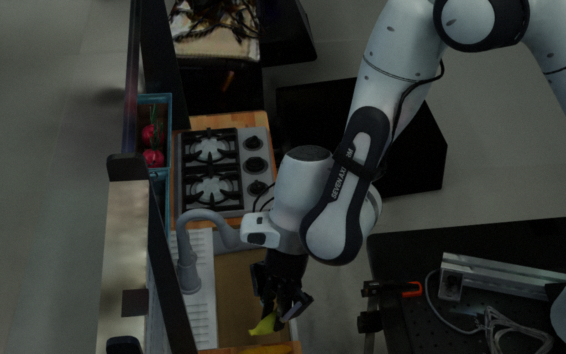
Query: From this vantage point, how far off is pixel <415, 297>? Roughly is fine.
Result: About 1.5 meters.
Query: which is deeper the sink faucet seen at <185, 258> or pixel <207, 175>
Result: Pixel <207, 175>.
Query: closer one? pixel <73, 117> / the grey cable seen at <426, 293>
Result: The grey cable seen at <426, 293>.
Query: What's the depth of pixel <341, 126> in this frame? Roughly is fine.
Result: About 2.6 meters.
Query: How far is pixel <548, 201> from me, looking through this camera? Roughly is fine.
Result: About 2.6 meters.
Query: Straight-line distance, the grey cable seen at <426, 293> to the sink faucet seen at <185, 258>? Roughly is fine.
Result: About 0.5 meters.
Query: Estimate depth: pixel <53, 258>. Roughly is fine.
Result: About 2.5 meters.
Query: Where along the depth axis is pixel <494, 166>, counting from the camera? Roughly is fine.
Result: About 2.8 meters.
